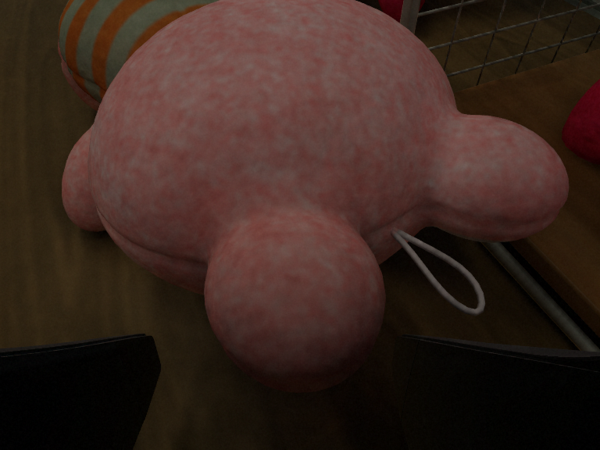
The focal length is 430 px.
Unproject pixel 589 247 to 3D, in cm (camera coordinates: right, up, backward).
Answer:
(8.9, -0.7, -13.2)

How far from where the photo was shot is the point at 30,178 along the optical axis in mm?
187

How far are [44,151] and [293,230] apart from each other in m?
0.169

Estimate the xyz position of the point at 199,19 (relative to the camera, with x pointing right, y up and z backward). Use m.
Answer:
(-0.024, 0.049, -0.103)

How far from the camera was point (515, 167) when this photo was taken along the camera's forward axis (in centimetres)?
9.8

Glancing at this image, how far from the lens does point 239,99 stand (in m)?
0.088

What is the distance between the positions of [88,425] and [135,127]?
0.059 m

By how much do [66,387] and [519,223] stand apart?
0.098 m

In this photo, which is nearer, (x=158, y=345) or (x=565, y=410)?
(x=565, y=410)

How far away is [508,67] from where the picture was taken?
9.04 inches

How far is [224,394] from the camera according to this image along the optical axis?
0.414 ft

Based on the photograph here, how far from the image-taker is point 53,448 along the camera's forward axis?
65 mm

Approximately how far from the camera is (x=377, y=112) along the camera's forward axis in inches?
3.73

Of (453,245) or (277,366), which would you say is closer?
(277,366)

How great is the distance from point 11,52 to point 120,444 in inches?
10.35

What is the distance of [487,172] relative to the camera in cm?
9.8

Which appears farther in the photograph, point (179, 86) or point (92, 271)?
point (92, 271)
